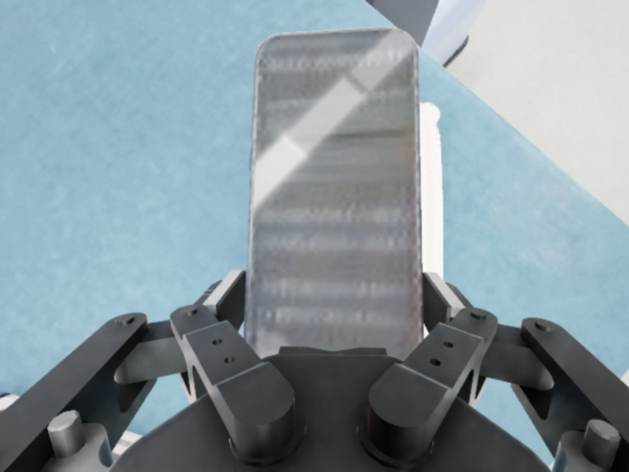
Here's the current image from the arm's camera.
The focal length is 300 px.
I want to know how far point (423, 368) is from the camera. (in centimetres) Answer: Approximately 6.8 centimetres.
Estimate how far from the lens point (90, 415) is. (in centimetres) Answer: Somewhere near 7.6 centimetres.
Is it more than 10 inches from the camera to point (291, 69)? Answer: no
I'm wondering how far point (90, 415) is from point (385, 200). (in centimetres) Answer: They're about 12.5 centimetres apart.
